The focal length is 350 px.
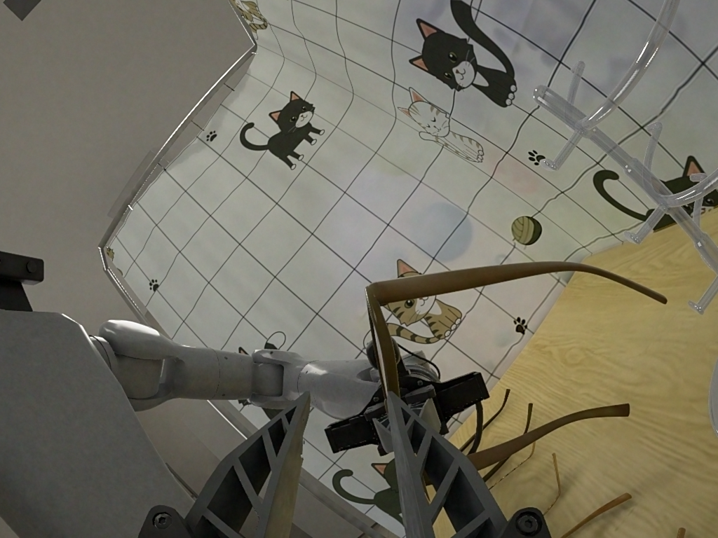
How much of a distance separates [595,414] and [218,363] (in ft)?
1.728

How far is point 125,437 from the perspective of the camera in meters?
0.263

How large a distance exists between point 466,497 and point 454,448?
0.54 inches

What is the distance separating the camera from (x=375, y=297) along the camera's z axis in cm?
12.8

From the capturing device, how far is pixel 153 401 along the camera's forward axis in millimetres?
430

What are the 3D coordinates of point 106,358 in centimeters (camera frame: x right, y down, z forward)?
(-32.8, 11.6, 35.5)

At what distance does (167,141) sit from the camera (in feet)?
2.656

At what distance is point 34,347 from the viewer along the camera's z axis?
239 mm

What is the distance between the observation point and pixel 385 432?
20.4cm

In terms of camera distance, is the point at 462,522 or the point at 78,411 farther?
the point at 78,411

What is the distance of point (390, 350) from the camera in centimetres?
11.1

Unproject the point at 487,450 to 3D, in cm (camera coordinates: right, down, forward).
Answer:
(8.4, 11.9, 19.4)

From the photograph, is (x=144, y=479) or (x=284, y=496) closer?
(x=284, y=496)

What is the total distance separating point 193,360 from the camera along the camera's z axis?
1.615 feet

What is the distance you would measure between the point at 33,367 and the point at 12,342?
0.037 meters

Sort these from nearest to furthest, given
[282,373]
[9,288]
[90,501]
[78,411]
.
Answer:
[90,501] → [78,411] → [9,288] → [282,373]

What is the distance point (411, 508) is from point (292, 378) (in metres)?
0.523
